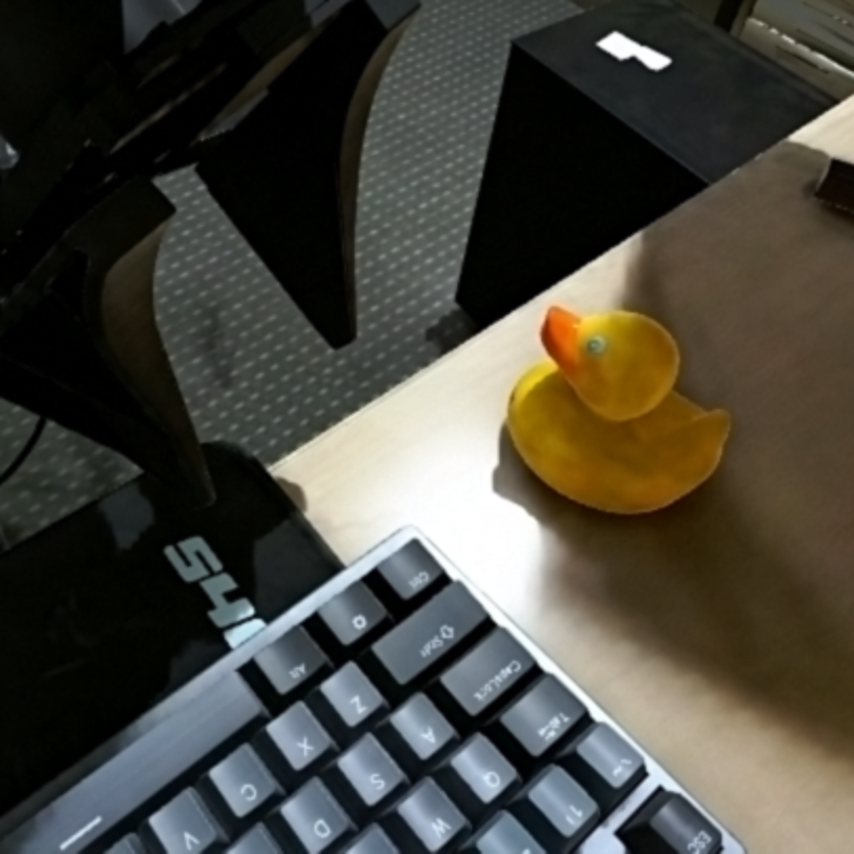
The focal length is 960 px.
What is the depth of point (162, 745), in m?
0.261
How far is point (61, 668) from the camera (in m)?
0.303
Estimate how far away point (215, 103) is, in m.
0.232
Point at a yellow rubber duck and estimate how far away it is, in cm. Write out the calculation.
Location: (620, 431)
Endpoints: (526, 371), (719, 456)
Size in the image = √((719 − 526)² + (456 − 371)²) = 211 px
Actual size ≈ 7.2 cm
Depth = focal length × actual size ÷ size in the image = 960 × 7.2 ÷ 211 = 32.8 cm
